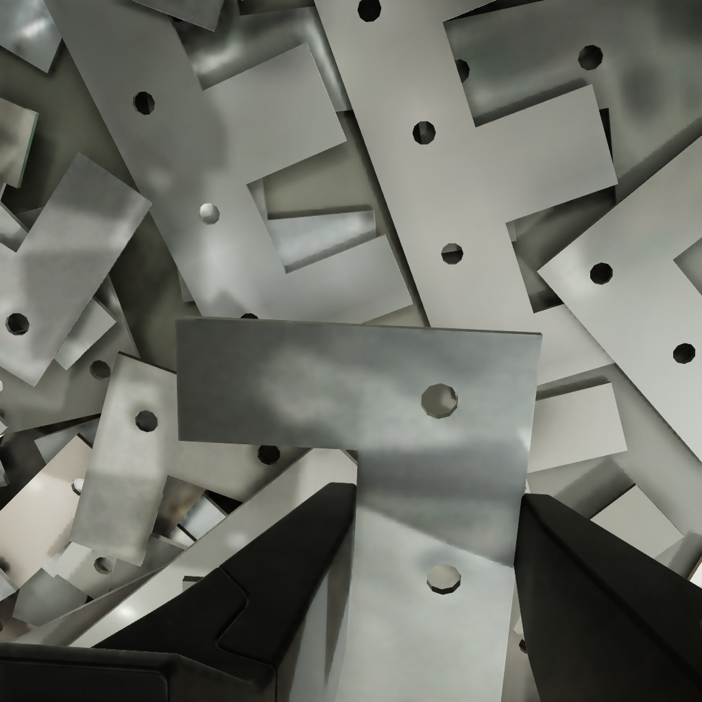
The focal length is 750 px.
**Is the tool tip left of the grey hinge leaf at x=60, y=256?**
No

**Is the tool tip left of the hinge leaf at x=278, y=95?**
No

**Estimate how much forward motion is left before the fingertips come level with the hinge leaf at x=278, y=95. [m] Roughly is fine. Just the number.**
0.07

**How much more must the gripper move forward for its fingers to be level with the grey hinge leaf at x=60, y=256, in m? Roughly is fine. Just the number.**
0.06

